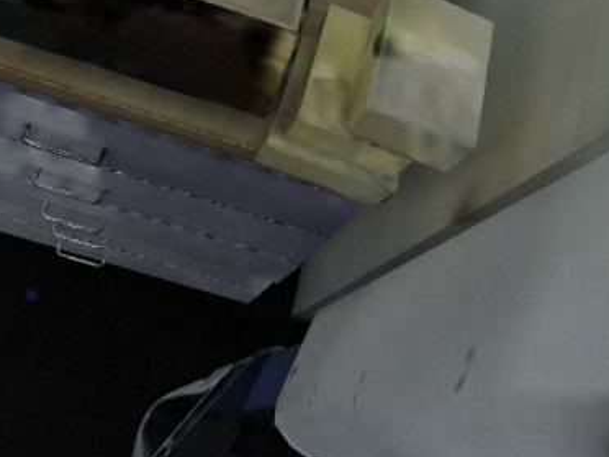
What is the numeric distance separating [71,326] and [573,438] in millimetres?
1322

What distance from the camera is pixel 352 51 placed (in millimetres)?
677

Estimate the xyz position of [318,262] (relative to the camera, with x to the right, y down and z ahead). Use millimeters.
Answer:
(30, 80, 1455)

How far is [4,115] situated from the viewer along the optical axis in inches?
29.59

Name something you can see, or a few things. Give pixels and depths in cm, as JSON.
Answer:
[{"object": "counter drawer", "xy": [266, 185], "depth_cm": 79.0}, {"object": "pale yellow block", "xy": [326, 108], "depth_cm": 64.5}]

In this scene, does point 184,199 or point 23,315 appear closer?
point 184,199

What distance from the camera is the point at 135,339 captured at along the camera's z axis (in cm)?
143.2

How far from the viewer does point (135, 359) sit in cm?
141.9

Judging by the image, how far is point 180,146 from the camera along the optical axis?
0.736 m

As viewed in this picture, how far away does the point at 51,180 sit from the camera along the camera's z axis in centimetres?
92.4

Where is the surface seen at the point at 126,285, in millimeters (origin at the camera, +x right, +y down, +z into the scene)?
(-429, 138, 1464)

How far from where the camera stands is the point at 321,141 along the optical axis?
2.168ft

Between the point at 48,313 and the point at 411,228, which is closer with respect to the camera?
the point at 411,228

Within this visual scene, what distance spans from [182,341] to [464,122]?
3.346 ft

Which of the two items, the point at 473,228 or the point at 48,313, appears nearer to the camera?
the point at 473,228

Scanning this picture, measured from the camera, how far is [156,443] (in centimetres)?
109.8

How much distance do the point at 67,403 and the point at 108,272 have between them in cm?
31.4

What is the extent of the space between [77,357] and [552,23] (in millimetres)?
1148
